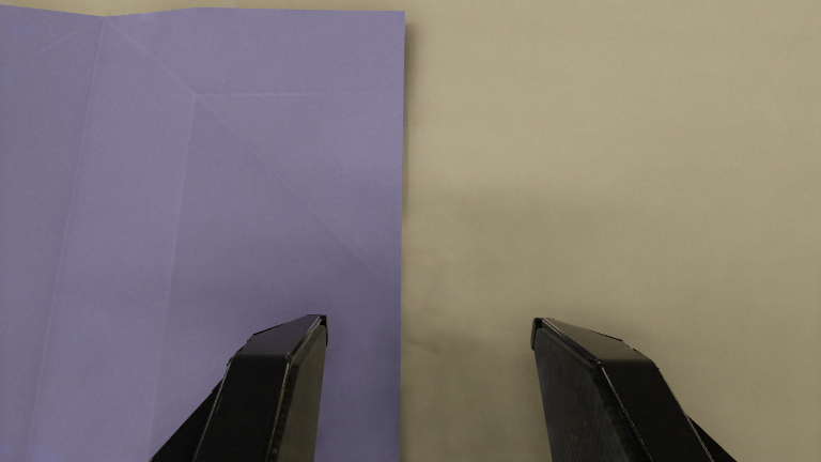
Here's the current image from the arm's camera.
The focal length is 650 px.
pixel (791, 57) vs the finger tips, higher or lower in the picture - Higher.
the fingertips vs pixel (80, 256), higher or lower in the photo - Lower.
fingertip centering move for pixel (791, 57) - Right by 9.3 cm; up by 3.2 cm.
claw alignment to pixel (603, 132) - Right by 4.3 cm; up by 1.8 cm.
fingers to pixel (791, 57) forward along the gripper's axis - 7.1 cm.
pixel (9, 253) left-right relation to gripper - Left.
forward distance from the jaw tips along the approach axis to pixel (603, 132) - 5.5 cm.
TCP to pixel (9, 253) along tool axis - 3.0 cm.
